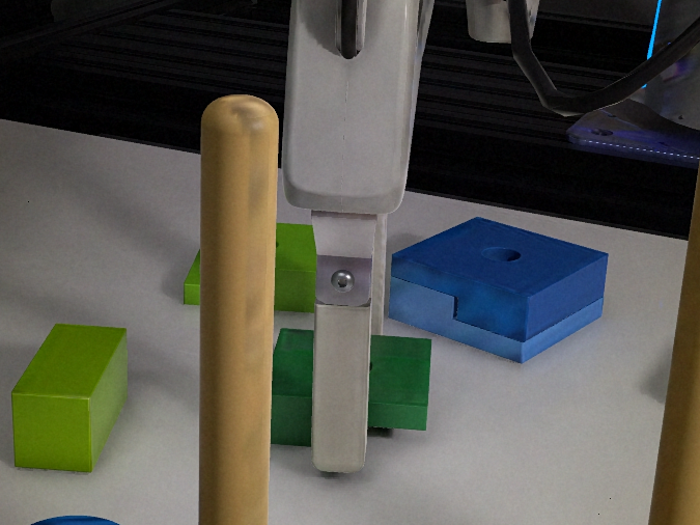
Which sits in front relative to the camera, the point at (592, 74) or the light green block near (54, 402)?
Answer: the light green block near (54, 402)
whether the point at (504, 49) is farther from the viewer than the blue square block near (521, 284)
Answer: yep
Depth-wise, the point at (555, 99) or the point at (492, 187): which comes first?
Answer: the point at (555, 99)
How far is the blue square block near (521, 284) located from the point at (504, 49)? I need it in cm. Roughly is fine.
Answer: 75 cm
